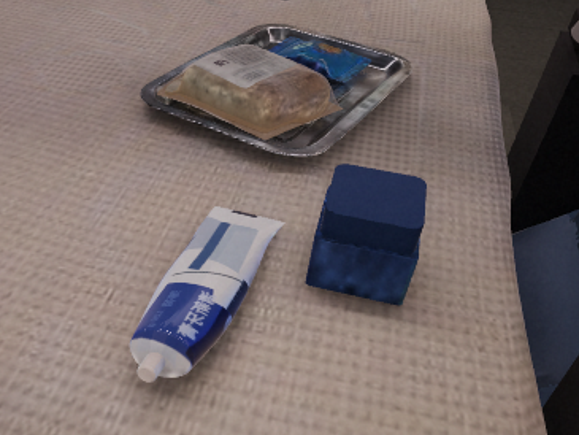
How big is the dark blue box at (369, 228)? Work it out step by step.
Actual size ≈ 8.3 cm
Edges: (355, 296), (383, 170)
Apparent size = sqrt((383 - 355)^2 + (296 - 170)^2) = 129 px
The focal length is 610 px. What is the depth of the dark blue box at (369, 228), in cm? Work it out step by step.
Depth = focal length * actual size / apparent size = 610 * 8.3 / 129 = 39.2 cm
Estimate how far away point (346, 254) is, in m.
0.373
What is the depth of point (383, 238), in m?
0.360
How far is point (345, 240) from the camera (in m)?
0.369
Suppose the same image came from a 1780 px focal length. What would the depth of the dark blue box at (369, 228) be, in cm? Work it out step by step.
Depth = focal length * actual size / apparent size = 1780 * 8.3 / 129 = 114.5 cm
